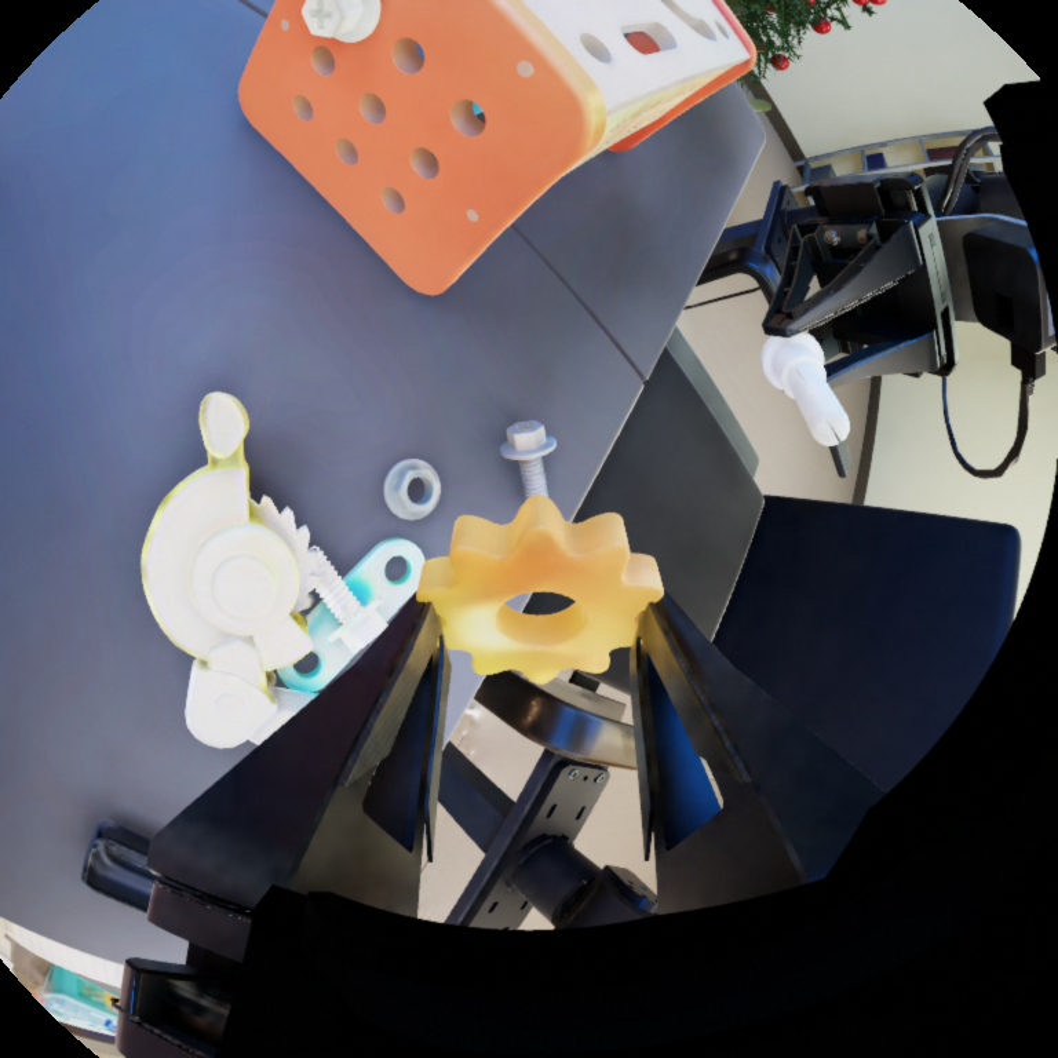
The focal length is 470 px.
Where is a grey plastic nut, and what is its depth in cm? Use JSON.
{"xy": [411, 511], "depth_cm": 24.8}
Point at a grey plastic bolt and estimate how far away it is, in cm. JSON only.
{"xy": [528, 455], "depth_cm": 25.8}
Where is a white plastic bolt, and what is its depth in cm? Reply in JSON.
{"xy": [357, 620], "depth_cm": 20.2}
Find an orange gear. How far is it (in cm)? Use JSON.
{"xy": [547, 553], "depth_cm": 8.8}
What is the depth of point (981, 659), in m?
0.42
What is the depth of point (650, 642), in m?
0.09
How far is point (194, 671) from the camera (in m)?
0.16
